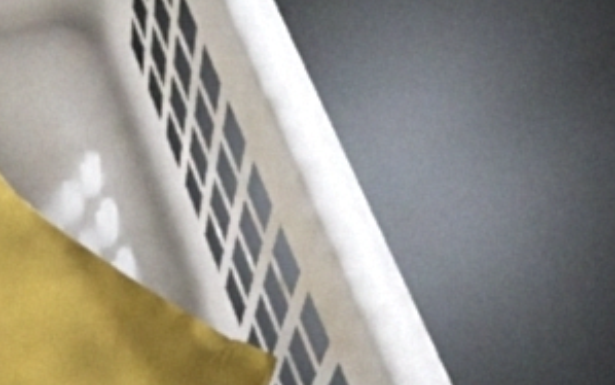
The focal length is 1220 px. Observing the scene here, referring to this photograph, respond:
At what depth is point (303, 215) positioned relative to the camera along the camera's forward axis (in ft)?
0.840

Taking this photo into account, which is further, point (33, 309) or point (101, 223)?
point (101, 223)

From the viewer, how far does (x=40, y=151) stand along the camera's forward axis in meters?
0.387

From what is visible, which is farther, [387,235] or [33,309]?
[387,235]

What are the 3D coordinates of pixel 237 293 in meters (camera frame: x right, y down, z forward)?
(-0.022, 0.031, 0.375)

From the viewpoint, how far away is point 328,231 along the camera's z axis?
24.7 centimetres

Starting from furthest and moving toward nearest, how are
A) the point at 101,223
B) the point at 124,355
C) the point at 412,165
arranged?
the point at 412,165, the point at 101,223, the point at 124,355

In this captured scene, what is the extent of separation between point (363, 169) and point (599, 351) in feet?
0.310

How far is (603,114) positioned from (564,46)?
0.031 meters

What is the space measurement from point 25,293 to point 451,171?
16.0 centimetres

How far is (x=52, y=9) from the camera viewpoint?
411 mm

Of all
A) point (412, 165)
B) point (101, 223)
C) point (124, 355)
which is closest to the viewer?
point (124, 355)

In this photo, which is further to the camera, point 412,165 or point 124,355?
point 412,165

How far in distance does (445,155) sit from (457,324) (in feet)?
0.204

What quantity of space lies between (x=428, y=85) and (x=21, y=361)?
19.1 cm

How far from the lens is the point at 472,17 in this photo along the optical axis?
0.447 m

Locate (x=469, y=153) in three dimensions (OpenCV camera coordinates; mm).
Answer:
(55, -13, 416)

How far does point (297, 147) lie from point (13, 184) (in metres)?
0.154

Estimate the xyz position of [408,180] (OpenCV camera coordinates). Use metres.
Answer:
(0.033, -0.004, 0.406)

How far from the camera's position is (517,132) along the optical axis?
1.389ft

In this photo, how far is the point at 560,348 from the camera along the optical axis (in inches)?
15.08

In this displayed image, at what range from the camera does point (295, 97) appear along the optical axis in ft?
0.855

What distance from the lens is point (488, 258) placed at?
396mm
